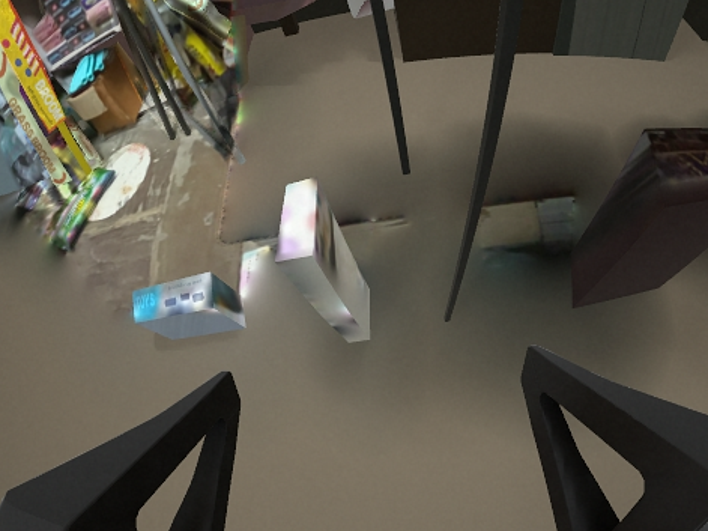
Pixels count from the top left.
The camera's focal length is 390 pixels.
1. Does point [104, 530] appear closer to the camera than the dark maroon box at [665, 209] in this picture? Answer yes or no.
Yes.
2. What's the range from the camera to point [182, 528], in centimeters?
8.1 centimeters.
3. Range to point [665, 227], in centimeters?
46.6 centimeters.
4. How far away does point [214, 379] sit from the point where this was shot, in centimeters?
10.2 centimeters.
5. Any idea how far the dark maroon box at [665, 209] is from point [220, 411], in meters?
0.572 meters.
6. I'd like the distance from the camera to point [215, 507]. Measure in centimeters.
8.7 centimeters.
